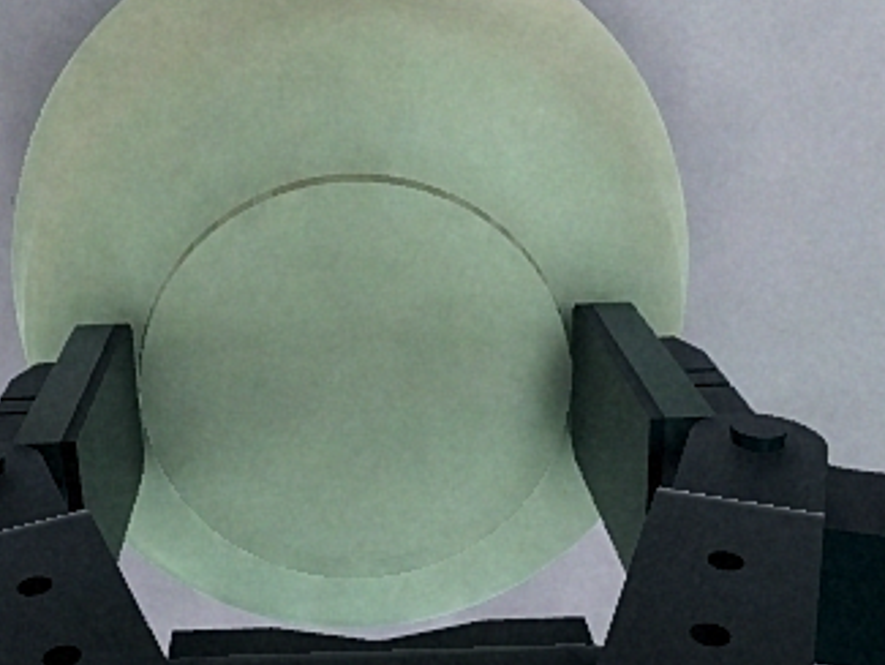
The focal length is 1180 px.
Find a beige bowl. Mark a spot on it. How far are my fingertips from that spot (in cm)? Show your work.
Where the fingertips would meet: pixel (355, 390), depth: about 15.4 cm
Beige bowl: pixel (311, 361), depth: about 15.3 cm
Ahead = object depth - fingertip depth = 15.3 - 15.4 = -0.1 cm
Right of the fingertips: about -0.6 cm
Down from the fingertips: about -0.4 cm
Distance = sqrt(ahead^2 + right^2 + down^2) = sqrt((-0.1)^2 + (-0.6)^2 + (-0.4)^2) = 0.7 cm
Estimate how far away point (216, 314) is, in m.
0.151
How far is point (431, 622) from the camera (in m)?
0.248
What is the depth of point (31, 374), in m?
0.147
